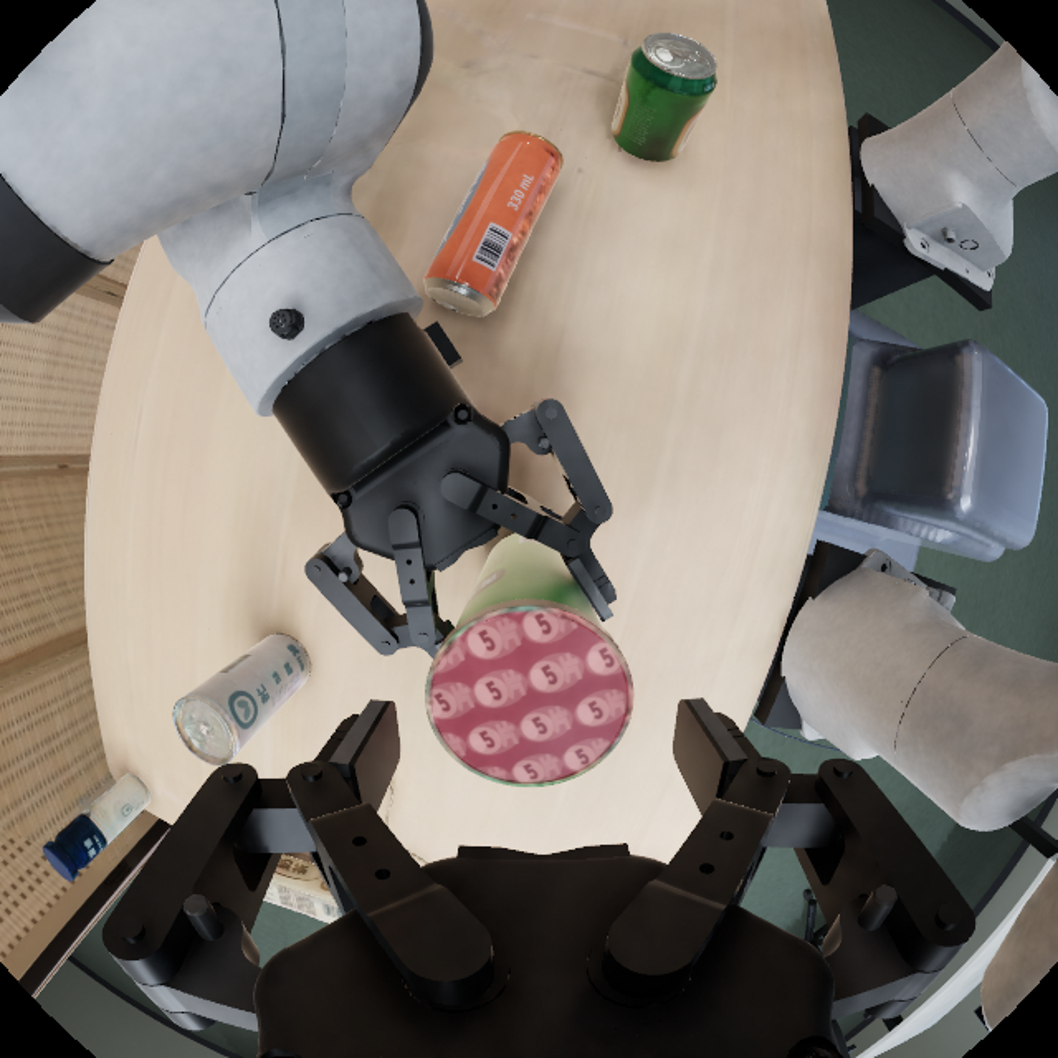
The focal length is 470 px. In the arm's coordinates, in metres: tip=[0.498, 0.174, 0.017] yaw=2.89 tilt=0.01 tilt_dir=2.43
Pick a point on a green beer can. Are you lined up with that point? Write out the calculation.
Green beer can: pixel (642, 121)
Spot straight below the gripper: (536, 704)
Offset right in the image ≈ 0.085 m
Offset up in the image ≈ 0.354 m
Image right, in the arm's axes = (cos(yaw), sin(yaw)) = (cos(2.89), sin(2.89)) = (-0.969, 0.249)
Image up, in the arm's axes = (-sin(yaw), cos(yaw)) = (-0.249, -0.969)
Move = offset right · image right + offset up · image up = 0.085 · (-0.969, 0.249) + 0.354 · (-0.249, -0.969) = (-0.171, -0.322) m
Goal = tip + move = (0.498, 0.174) + (-0.171, -0.322) = (0.327, -0.148) m
Distance to move = √((-0.171)² + (-0.322)²) = 0.365 m
Lined up (within 0.02 m)? 0.365 ≥ 0.02, so no
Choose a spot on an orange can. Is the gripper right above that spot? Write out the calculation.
Orange can: pixel (495, 250)
Spot straight below the gripper: (536, 704)
Offset right in the image ≈ -0.023 m
Offset up in the image ≈ 0.226 m
Image right, in the arm's axes = (cos(yaw), sin(yaw)) = (cos(2.89), sin(2.89)) = (-0.969, 0.249)
Image up, in the arm's axes = (-sin(yaw), cos(yaw)) = (-0.249, -0.969)
Move = offset right · image right + offset up · image up = -0.023 · (-0.969, 0.249) + 0.226 · (-0.249, -0.969) = (-0.034, -0.225) m
Goal = tip + move = (0.498, 0.174) + (-0.034, -0.225) = (0.464, -0.051) m
Distance to move = √((-0.034)² + (-0.225)²) = 0.228 m
Lined up (within 0.02 m)? 0.228 ≥ 0.02, so no
